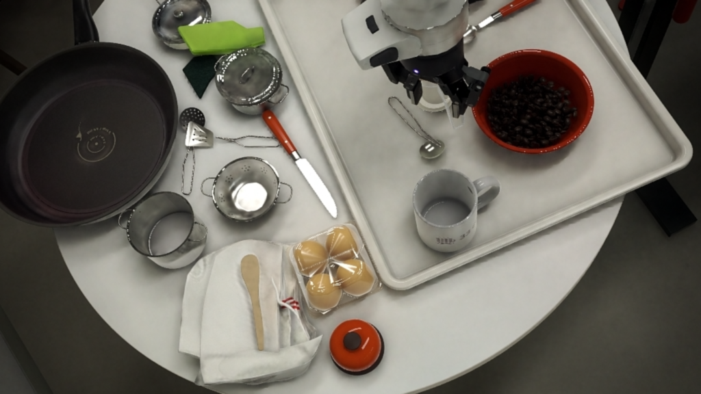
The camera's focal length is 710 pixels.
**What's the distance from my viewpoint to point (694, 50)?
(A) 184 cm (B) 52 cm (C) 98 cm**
(A) 184 cm

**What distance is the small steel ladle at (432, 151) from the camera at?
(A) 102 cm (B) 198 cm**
(A) 102 cm

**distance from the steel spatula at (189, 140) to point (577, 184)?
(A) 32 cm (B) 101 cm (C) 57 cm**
(C) 57 cm

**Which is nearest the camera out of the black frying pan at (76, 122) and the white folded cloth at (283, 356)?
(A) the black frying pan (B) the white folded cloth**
(B) the white folded cloth

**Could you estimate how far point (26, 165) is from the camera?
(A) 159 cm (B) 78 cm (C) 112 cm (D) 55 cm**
(C) 112 cm

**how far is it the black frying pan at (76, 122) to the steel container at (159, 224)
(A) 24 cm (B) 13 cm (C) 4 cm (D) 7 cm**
(A) 24 cm

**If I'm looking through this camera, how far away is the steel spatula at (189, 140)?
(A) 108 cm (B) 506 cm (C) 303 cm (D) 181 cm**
(A) 108 cm

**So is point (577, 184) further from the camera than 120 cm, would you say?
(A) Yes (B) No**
(B) No

